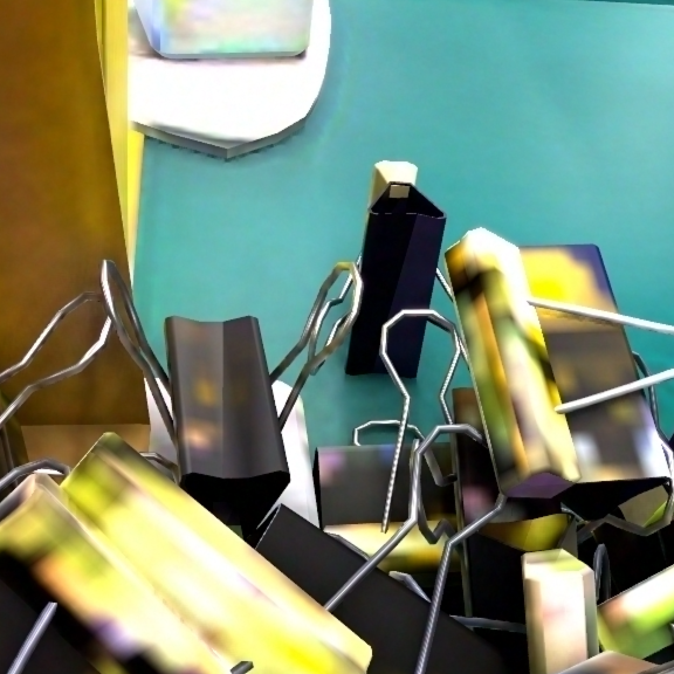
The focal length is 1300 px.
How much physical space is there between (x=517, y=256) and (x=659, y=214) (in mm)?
177

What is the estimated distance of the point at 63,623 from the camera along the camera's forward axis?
0.476 ft

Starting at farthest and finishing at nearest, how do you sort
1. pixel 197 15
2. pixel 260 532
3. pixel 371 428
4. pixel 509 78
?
pixel 509 78 > pixel 197 15 > pixel 371 428 > pixel 260 532

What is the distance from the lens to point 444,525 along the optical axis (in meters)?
0.200

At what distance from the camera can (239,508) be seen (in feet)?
0.676

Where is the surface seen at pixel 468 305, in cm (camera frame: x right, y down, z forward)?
(2.0, -0.5, 19.8)

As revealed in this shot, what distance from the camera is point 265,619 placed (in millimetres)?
148

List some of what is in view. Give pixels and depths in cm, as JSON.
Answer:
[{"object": "binder clip", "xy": [215, 463], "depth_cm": 19.5}]

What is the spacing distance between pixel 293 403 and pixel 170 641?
6.5 cm

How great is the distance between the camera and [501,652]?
0.187 metres

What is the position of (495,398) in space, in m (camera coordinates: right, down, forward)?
(0.023, 0.009, 0.190)

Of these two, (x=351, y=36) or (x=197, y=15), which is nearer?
(x=197, y=15)

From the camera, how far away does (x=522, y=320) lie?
196 millimetres

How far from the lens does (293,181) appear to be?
0.365 m

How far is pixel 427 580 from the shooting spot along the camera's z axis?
0.773ft

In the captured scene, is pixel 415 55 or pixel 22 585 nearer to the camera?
pixel 22 585

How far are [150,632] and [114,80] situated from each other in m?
0.118

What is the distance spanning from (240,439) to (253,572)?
0.051 meters
